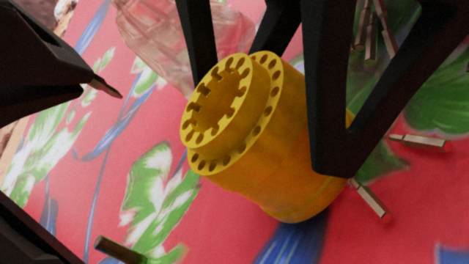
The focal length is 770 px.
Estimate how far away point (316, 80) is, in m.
0.225
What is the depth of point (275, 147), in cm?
25.3
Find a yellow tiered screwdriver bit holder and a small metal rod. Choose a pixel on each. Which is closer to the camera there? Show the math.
Yellow tiered screwdriver bit holder: pixel (235, 103), depth ≈ 25.4 cm
Small metal rod: pixel (372, 17), depth ≈ 30.4 cm
Comparison: 25.4 < 30.4
Closer to the camera: yellow tiered screwdriver bit holder
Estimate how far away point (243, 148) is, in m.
0.256
